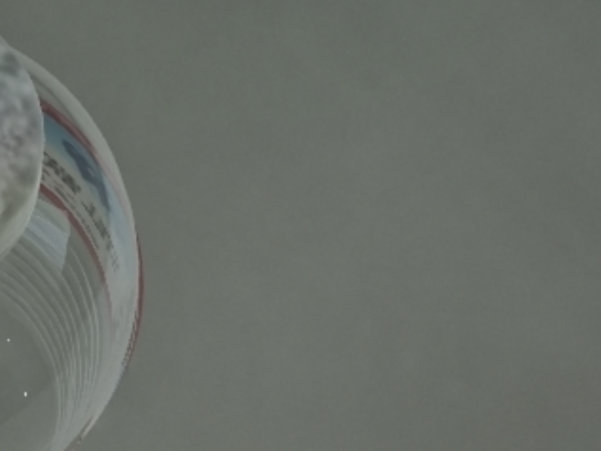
Find the depth of pixel (435,251). Measure in cm. Number only.
34.1
Depth estimate for pixel (454,262), please. Measure in cm. Number only.
34.1
Less than 69 cm from the camera: is that where pixel (309,319) is? Yes or no?
Yes
Okay, pixel (509,72) versus pixel (222,427): which one's closer to the camera?
pixel (222,427)
Pixel (509,72) and pixel (435,251): distance, in cm? Number only.
5.7
please estimate depth for pixel (270,120)
Measure in cm. Number only.
33.9
